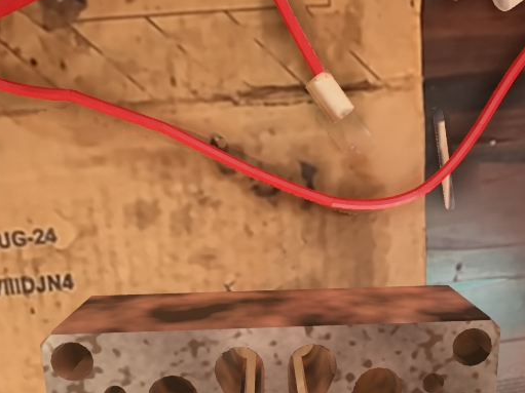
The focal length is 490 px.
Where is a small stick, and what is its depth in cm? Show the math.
Pixel: (438, 123)
Endpoints: (437, 109), (444, 164)
Apparent span = sqrt((444 - 437)**2 + (164 - 109)**2) = 55 px
Actual span ~ 2.2 cm
Depth = focal length * actual span / apparent span = 490 * 2.2 / 55 = 19.6 cm
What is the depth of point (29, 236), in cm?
19.8
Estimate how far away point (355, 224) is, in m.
0.205
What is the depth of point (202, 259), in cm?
20.4
